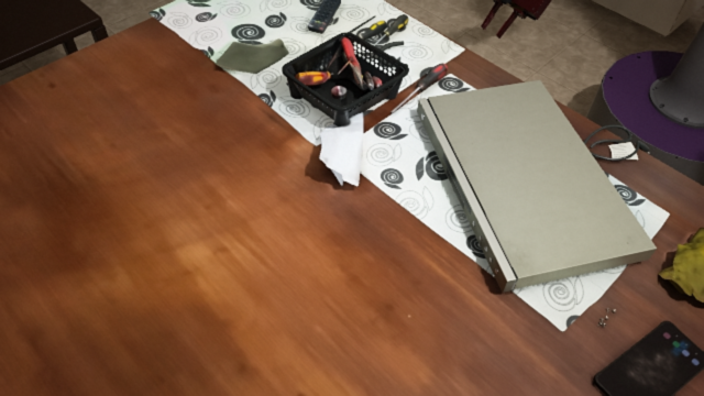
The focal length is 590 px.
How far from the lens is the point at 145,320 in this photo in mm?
904

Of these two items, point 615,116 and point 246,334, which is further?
point 615,116

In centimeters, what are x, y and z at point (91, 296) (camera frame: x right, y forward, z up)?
(-40.6, 92.8, -15.3)

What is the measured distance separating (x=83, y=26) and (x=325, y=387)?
1606mm

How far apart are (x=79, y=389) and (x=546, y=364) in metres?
0.67

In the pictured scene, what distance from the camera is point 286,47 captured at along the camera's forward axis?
1332 mm

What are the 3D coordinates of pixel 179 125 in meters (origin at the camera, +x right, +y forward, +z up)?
(-0.339, 1.170, 0.142)

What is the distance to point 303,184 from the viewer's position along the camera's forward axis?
1083mm

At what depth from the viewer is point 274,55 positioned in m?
1.31

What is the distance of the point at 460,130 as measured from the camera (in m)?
1.12

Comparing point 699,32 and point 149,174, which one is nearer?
point 149,174

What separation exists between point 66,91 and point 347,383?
2.766 ft

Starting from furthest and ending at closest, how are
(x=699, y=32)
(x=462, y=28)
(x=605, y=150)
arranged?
(x=462, y=28) → (x=699, y=32) → (x=605, y=150)

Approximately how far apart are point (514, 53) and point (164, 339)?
2.19 metres

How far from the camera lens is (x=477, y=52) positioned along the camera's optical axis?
8.649ft

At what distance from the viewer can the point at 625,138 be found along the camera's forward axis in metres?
1.92

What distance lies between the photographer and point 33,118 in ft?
3.85

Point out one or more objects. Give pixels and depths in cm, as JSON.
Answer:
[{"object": "grey metal cover", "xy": [552, 194], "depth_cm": 102.5}, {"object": "white paper towel", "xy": [348, 162], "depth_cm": 106.6}, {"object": "patterned mat", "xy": [406, 157], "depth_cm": 112.8}, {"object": "olive green cloth", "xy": [254, 58], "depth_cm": 130.2}]
